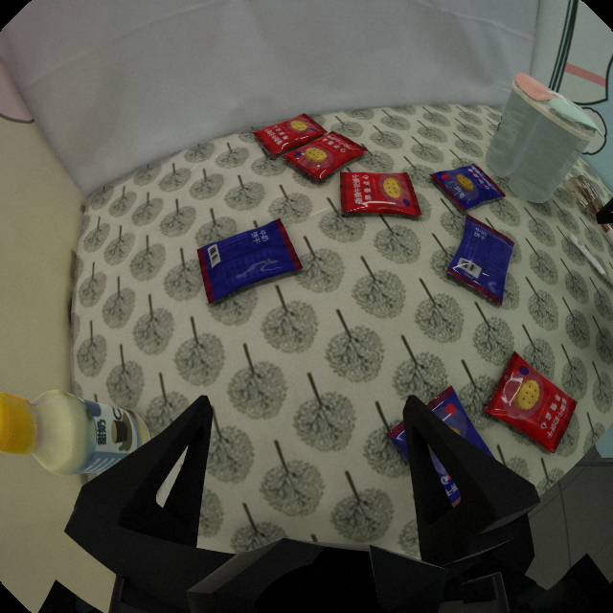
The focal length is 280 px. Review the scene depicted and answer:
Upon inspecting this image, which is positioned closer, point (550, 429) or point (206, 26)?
point (550, 429)

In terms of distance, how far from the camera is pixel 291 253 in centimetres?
27.5

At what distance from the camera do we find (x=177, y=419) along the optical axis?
0.101m

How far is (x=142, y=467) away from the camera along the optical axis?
0.231ft

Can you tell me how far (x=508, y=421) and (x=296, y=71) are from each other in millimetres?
520

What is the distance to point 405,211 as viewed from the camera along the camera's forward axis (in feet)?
0.941

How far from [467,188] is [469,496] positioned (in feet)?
1.133

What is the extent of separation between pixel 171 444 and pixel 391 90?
54.9 cm

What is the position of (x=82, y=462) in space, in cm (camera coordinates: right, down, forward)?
(-14.6, 10.2, 12.5)

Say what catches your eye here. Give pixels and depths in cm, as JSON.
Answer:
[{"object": "blue cookie packet", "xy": [478, 245], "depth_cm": 26.0}, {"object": "divided jar", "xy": [526, 139], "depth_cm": 24.8}]

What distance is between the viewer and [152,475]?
0.231 ft

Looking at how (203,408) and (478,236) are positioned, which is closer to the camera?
(203,408)

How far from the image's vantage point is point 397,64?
0.336 metres

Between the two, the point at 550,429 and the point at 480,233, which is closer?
the point at 550,429

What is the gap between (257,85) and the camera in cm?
33.5

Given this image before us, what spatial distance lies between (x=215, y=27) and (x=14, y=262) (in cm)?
38.6

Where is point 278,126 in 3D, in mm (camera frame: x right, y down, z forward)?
(-42, -265, 360)

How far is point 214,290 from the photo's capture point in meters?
0.263
